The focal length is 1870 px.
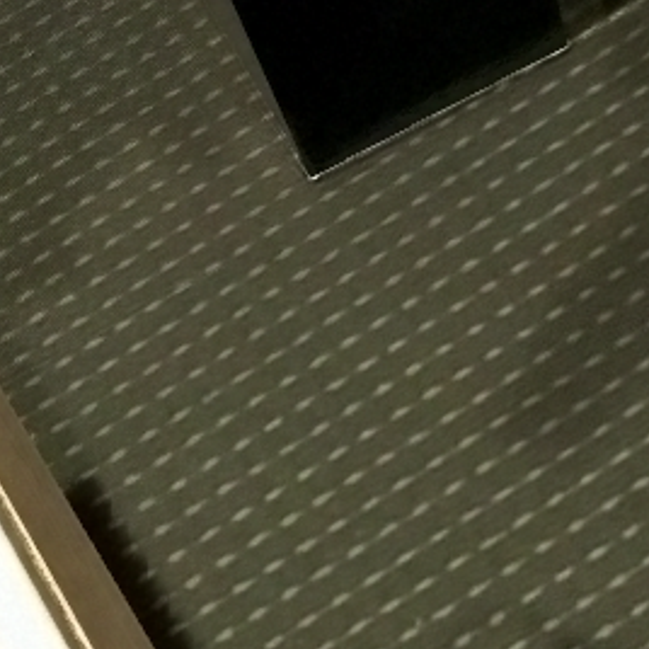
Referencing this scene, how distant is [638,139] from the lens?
4.718ft

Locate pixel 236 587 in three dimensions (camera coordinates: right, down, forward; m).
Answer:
(-0.063, 0.187, 1.325)

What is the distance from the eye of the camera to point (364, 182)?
148.2 cm

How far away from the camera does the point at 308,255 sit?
1.459 m

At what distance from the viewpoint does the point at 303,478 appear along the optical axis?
4.453 feet

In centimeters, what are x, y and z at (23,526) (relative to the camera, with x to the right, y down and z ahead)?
(-9.1, 6.1, 56.7)

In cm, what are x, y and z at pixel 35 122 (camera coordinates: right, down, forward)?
(-24.5, -17.1, 160.1)

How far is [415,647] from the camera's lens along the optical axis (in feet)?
4.157

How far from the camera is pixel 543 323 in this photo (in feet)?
4.509

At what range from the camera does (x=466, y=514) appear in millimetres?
1310

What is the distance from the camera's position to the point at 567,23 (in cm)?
151.4

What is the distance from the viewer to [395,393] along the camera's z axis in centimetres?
137.5
